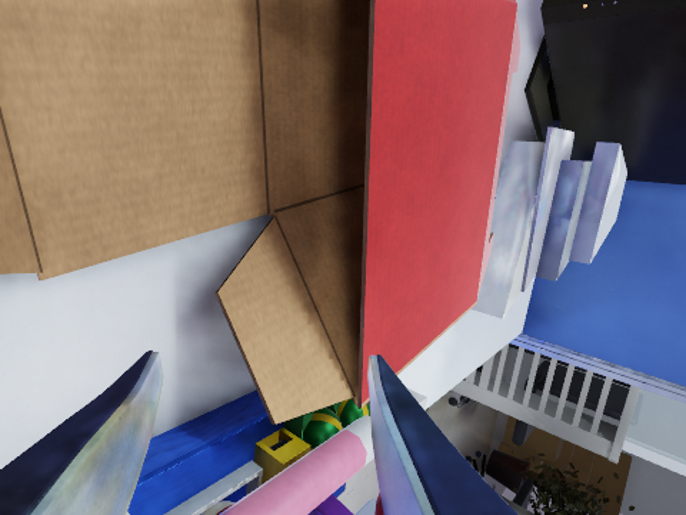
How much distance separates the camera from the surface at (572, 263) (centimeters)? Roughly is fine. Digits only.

80

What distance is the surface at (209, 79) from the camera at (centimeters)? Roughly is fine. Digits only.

19

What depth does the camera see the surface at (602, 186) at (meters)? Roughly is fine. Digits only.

0.58

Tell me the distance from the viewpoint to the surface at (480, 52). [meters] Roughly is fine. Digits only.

0.26

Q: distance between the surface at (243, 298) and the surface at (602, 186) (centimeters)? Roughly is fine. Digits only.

53

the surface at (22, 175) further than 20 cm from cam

Nope

